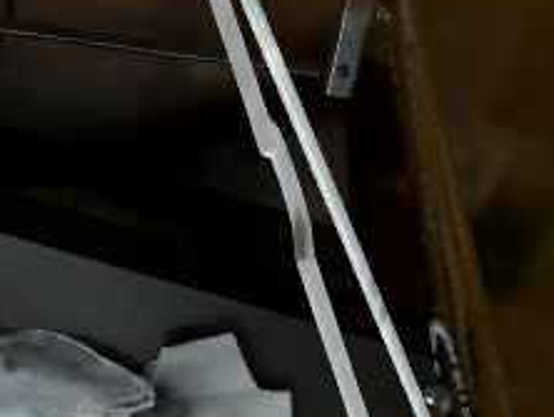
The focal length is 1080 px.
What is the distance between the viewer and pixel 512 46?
3.682ft

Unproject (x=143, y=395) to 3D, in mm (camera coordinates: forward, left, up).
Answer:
(770, 96, -135)

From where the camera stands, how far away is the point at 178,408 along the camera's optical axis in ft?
2.526

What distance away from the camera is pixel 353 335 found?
29.36 inches

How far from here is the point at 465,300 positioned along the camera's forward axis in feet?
1.499

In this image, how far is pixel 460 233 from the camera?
19.63 inches

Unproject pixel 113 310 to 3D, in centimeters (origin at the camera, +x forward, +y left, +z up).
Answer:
(73.7, 11.3, -7.1)

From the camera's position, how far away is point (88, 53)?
1126 millimetres

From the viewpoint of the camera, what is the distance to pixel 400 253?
85.1 cm

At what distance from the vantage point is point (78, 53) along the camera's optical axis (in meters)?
1.126

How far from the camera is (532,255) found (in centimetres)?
126.3
